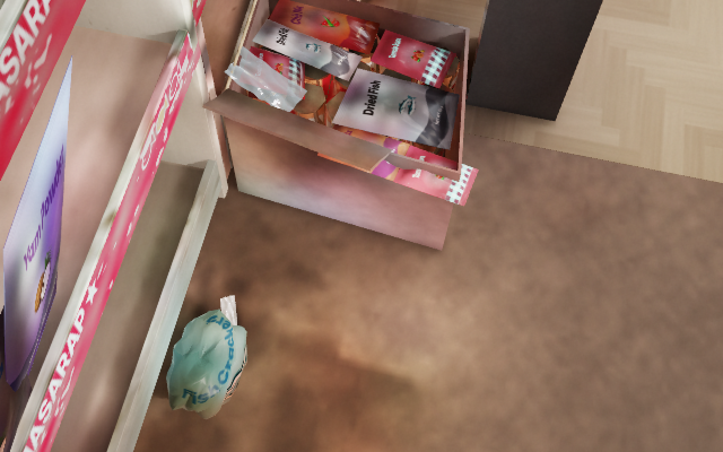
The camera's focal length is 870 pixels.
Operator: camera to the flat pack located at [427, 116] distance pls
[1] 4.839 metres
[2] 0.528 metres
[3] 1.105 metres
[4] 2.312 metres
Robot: 3
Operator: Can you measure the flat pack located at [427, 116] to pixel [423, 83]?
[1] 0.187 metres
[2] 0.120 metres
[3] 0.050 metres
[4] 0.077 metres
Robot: 4
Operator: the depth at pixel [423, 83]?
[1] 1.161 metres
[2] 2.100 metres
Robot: 1
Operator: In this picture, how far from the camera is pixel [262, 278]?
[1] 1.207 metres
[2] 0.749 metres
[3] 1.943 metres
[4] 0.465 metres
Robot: 1
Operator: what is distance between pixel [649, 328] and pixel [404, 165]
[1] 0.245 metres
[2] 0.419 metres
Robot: 2
